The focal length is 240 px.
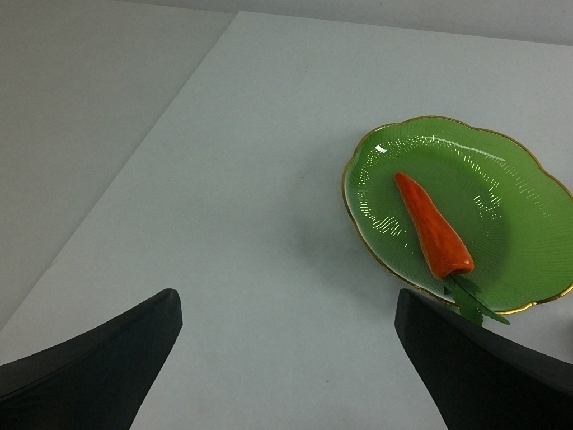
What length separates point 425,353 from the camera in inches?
3.54

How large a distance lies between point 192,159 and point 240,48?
0.29 m

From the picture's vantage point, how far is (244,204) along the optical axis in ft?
1.02

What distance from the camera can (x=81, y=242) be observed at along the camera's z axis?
0.29m

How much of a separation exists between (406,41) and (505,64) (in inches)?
7.16

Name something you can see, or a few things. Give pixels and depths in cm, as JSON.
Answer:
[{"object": "orange carrot", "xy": [437, 238], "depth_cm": 24.4}]

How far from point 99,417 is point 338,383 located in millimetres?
208

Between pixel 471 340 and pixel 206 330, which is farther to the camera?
pixel 206 330

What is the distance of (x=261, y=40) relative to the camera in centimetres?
49.5

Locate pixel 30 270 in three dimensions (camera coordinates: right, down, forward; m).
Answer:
(-0.306, 0.066, 0.283)

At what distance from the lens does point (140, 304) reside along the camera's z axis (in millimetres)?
93

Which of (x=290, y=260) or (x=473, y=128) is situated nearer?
(x=290, y=260)

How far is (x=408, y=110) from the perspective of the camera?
0.39 m

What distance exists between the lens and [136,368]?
0.08 meters

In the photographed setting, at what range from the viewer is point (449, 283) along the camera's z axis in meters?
0.23

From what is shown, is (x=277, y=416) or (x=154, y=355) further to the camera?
(x=277, y=416)

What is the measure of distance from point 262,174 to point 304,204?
7.5cm

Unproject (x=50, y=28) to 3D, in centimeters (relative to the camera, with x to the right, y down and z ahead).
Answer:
(-55.4, -43.7, 55.4)
